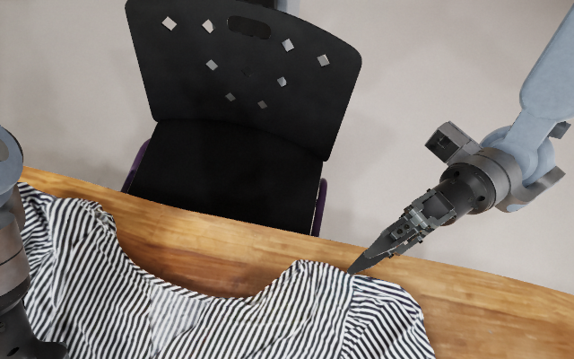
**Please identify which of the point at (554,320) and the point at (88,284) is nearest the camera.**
point at (88,284)

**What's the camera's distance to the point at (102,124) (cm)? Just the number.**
132.0

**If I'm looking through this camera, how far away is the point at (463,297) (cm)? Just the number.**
44.1

